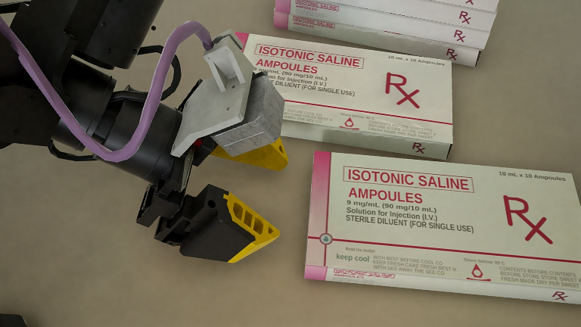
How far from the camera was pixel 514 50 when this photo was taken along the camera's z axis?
638 mm

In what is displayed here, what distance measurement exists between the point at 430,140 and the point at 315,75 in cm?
12.9

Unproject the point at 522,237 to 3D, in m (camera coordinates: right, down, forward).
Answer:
(0.183, 0.058, 0.460)

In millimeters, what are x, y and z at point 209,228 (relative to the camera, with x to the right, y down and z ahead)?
(-55, 45, 396)

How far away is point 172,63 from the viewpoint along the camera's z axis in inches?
16.66

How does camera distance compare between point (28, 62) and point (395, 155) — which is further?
point (395, 155)

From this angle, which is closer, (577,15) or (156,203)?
(156,203)

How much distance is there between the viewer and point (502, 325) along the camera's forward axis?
0.439 m

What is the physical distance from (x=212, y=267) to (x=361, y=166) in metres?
0.152

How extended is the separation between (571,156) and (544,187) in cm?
7.8

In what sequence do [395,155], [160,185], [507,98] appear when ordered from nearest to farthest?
[160,185] → [395,155] → [507,98]

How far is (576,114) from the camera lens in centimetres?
58.0

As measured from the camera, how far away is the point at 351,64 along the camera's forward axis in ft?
1.898

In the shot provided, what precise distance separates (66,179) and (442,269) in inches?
12.77

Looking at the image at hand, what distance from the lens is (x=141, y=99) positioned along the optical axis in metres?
0.396

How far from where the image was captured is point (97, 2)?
35.5 centimetres

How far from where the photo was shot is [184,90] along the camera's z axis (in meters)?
0.581
